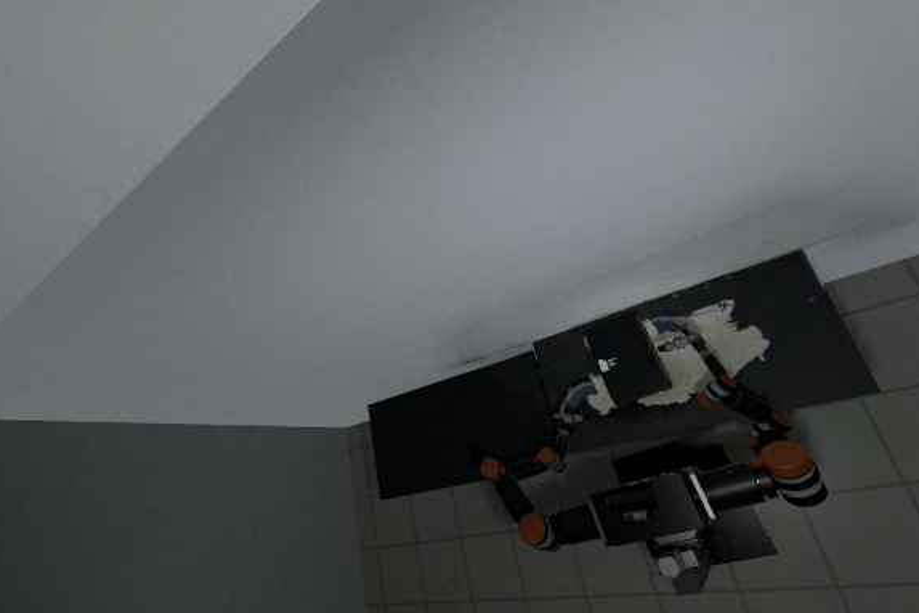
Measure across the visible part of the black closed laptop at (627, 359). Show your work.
Actual span ~ 39.8 cm
Opposite edges: (610, 319), (644, 397)
Span in pixels = sqrt((644 - 610)**2 + (397 - 319)**2) = 85 px
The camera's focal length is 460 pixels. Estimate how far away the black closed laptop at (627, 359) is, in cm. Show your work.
Distance = focal length * actual span / span in pixels = 460 * 39.8 / 85 = 215.4 cm
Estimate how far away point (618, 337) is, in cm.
220.7
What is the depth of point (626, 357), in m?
2.168
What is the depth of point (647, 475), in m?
2.366
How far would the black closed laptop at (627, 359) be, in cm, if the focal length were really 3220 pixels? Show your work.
Distance = focal length * actual span / span in pixels = 3220 * 39.8 / 85 = 1507.7 cm
